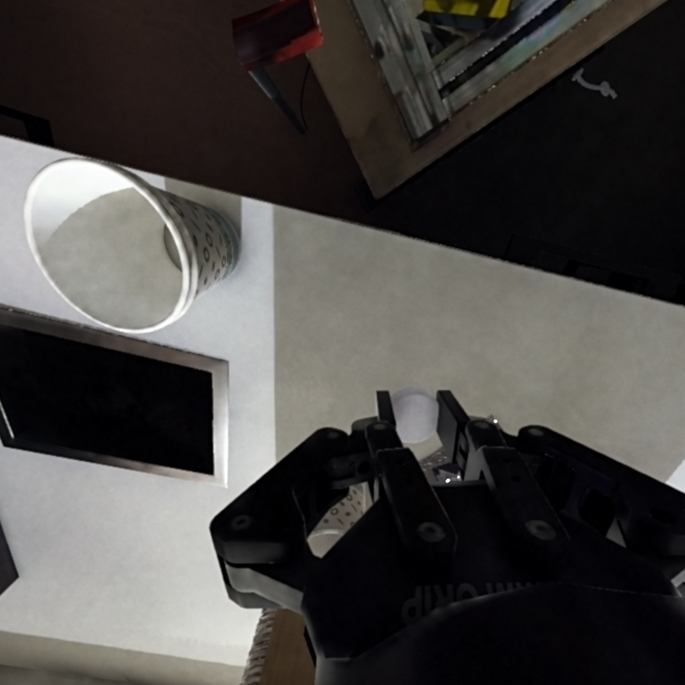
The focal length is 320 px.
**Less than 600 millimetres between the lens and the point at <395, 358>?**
Yes.

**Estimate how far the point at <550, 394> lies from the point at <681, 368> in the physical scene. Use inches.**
My estimate is 5.0 inches.

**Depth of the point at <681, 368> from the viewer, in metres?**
I'd say 0.306 metres.

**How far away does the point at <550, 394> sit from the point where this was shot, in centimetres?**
32.9 centimetres.

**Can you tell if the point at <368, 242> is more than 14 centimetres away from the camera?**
Yes.

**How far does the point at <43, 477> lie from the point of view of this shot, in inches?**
Looks like 17.3 inches.

